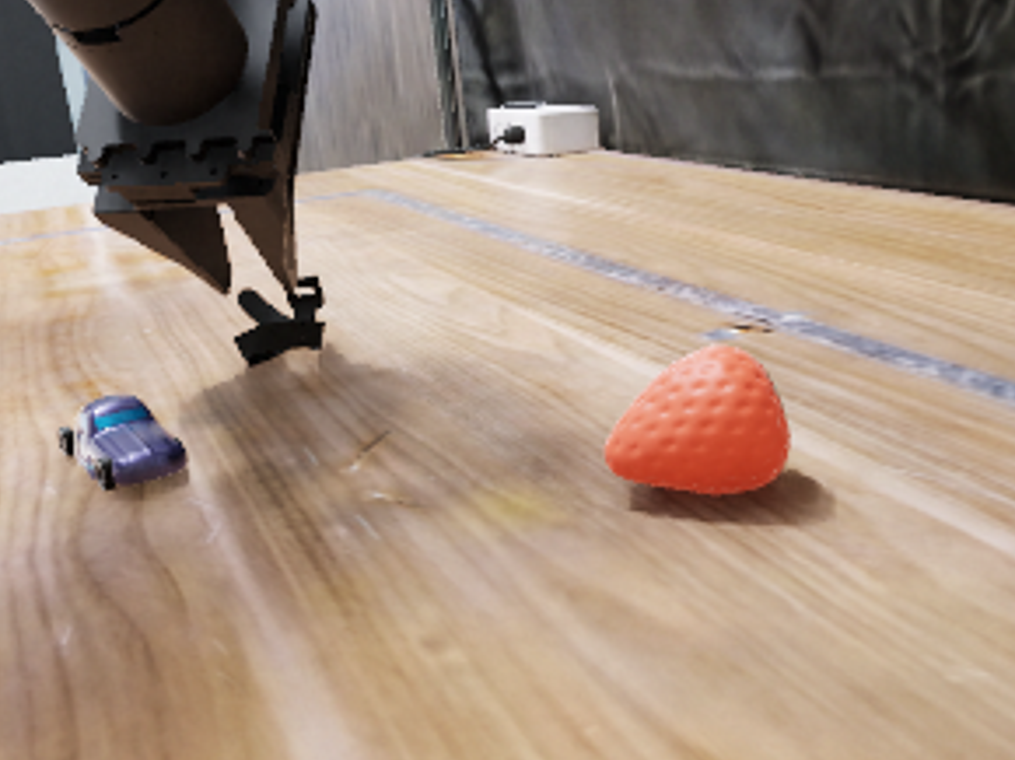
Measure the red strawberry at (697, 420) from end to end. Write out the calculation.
Physical span ≈ 4.6 cm
Opposite edges: (616, 420), (786, 420)
Span in the image = 786 − 616 = 170 px
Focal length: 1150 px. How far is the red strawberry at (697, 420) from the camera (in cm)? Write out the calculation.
Distance = focal length × physical span ÷ span in the image = 1150 × 4.6 ÷ 170 = 31.1 cm
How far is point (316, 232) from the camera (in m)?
0.847
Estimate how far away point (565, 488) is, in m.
0.342
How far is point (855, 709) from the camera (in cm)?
22.3
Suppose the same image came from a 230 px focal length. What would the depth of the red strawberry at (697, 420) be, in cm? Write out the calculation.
Distance = focal length × physical span ÷ span in the image = 230 × 4.6 ÷ 170 = 6.2 cm
